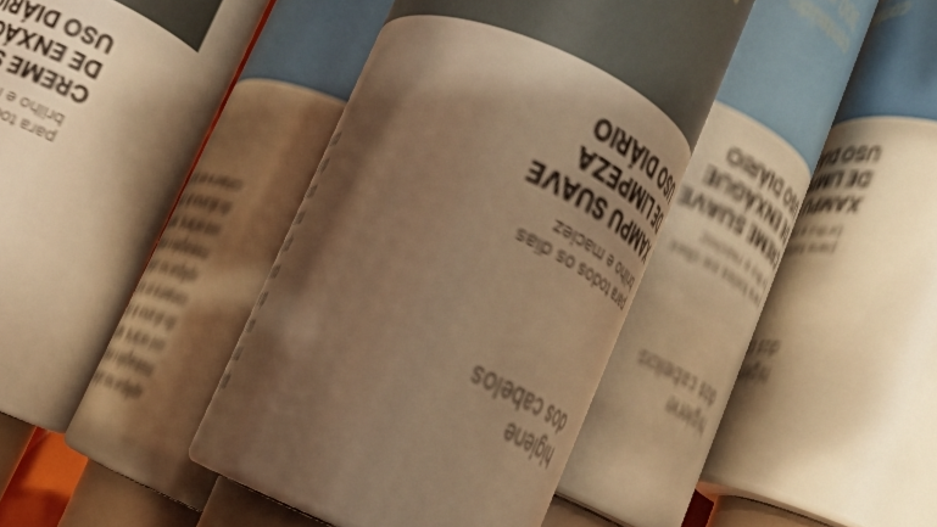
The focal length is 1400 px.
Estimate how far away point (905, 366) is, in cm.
25.9
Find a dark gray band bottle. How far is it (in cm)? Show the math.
Pixel: (445, 290)
Opposite edges: (360, 73), (671, 204)
Size in pixels = √((671 - 360)² + (204 - 73)²) = 337 px
Actual size ≈ 5.5 cm
Depth = focal length · actual size / size in pixels = 1400 · 5.5 / 337 = 22.8 cm
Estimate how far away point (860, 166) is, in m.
0.278
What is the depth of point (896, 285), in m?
0.264
